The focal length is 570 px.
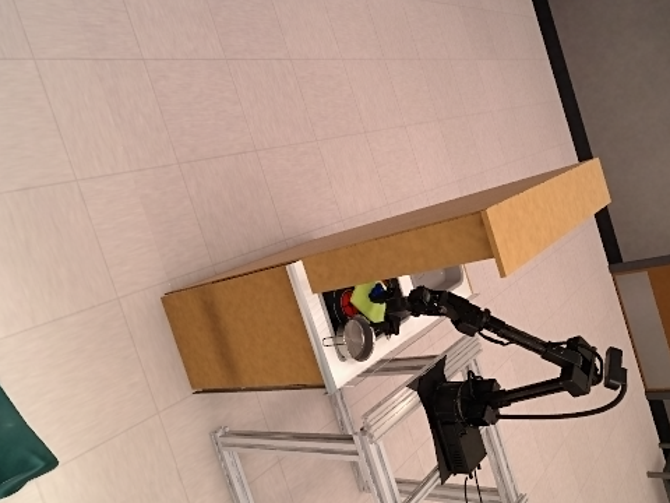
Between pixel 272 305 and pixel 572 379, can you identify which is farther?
pixel 272 305

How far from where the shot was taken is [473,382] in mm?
1262

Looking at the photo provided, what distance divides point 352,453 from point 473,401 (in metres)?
0.283

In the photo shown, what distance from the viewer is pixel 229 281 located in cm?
129.4

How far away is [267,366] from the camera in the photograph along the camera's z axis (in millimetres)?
1287

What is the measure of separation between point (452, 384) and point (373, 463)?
0.254 metres

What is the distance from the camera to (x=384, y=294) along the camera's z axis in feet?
3.769

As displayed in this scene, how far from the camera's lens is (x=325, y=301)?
1.176 m

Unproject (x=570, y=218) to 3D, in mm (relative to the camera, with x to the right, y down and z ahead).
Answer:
(463, -64, 1120)

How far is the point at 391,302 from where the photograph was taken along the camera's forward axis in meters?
1.102

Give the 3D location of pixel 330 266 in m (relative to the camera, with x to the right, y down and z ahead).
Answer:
(-0.010, 0.029, 1.108)

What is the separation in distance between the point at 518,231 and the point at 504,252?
73 millimetres

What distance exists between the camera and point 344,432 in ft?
6.151

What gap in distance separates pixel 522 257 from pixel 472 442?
1.774 feet

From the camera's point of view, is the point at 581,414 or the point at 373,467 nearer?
the point at 373,467

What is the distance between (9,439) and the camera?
3.536ft

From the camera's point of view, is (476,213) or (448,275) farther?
(448,275)
